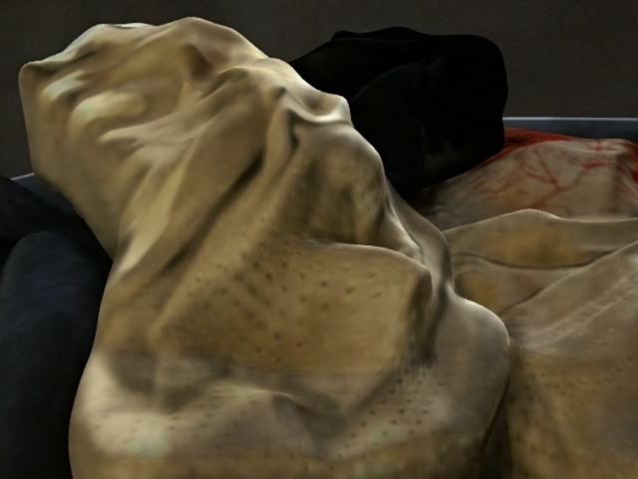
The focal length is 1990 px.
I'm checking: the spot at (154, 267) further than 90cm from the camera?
no
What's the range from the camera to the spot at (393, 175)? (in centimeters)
56.8cm
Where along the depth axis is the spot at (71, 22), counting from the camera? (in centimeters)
145.6cm
